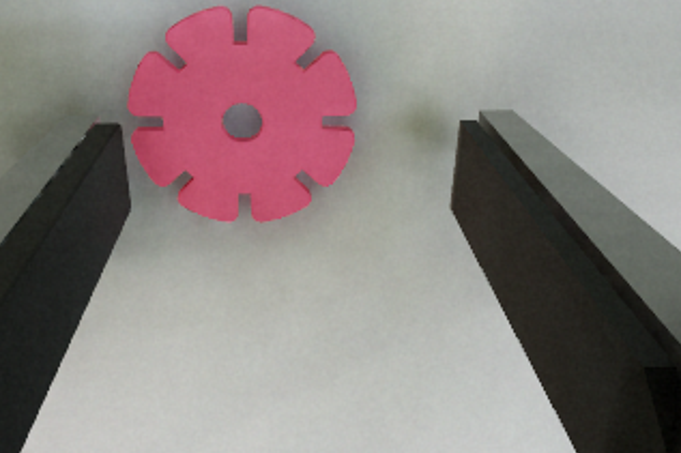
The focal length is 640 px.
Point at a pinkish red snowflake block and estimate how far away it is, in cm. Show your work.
Location: (211, 159)
Opposite edges: (133, 113), (350, 113)
Apparent span = 350 − 133 = 217 px
Real span ≈ 3.1 cm
Depth = focal length × real span ÷ apparent span = 640 × 3.1 ÷ 217 = 9.1 cm
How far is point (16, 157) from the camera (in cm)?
9.7
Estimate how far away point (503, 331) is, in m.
0.11
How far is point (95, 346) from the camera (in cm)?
11.2
